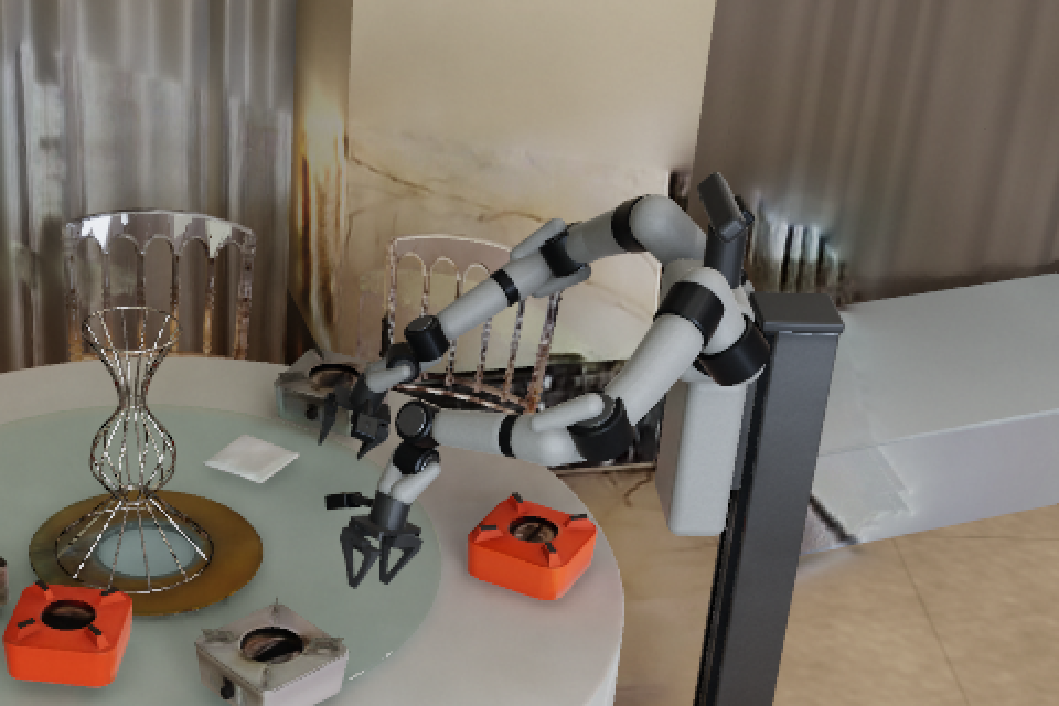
Input: width of the orange stove at (515, 548)?
1: 0.31 metres
2: 0.49 metres
3: 0.20 metres
Output: 3
Input: Taking depth into account, what's the distance between the grey stove at (281, 649) and the orange stove at (515, 548)?
1: 0.49 metres
2: 0.25 metres
3: 0.95 metres
Output: 1
Input: Find the distance between the orange stove at (515, 548) and the camera.
1: 1.59 metres
2: 0.74 metres
3: 3.42 metres
Output: 3
